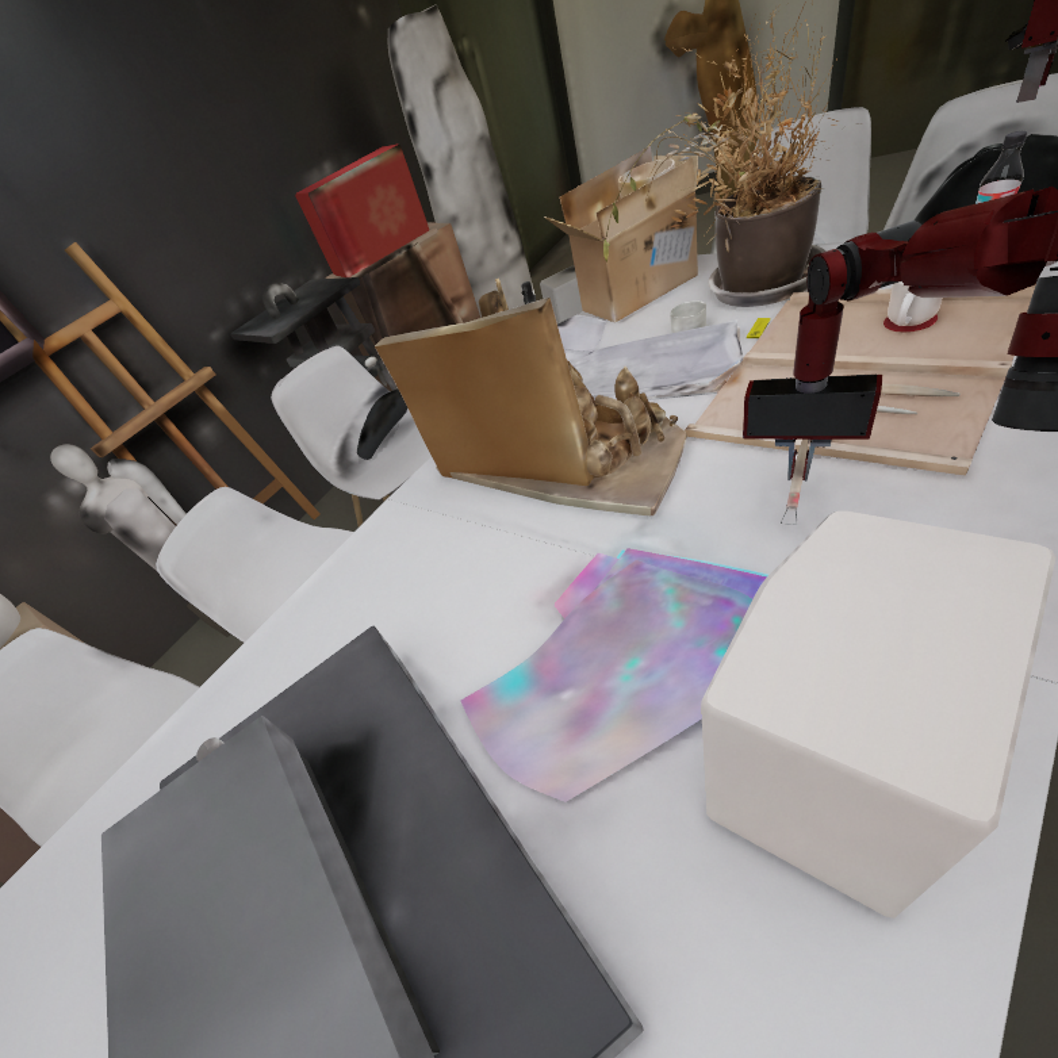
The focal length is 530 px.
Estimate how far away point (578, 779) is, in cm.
70.1
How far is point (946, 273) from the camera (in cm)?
46.2
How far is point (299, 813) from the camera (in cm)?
57.1
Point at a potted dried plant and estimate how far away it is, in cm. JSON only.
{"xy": [763, 242], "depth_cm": 122.9}
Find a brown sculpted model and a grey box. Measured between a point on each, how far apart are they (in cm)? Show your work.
Brown sculpted model: at (513, 421), depth ≈ 101.7 cm
Grey box: at (305, 1009), depth ≈ 44.8 cm
Difference across the image ≈ 70.5 cm
Depth difference = 101.7 − 44.8 = 56.9 cm
Total distance = √(difference across the image² + depth difference²) = √(70.5² + 56.9²) = 90.6 cm
